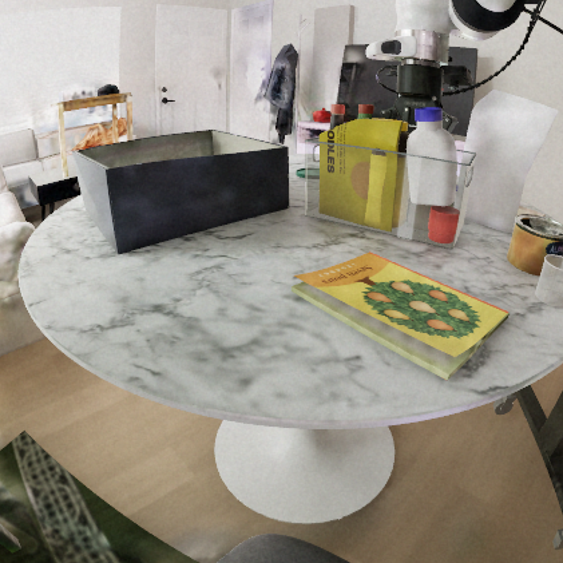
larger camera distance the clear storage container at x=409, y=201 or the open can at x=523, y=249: clear storage container
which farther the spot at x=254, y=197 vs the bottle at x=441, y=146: spot at x=254, y=197
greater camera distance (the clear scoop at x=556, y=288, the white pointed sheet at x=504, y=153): white pointed sheet
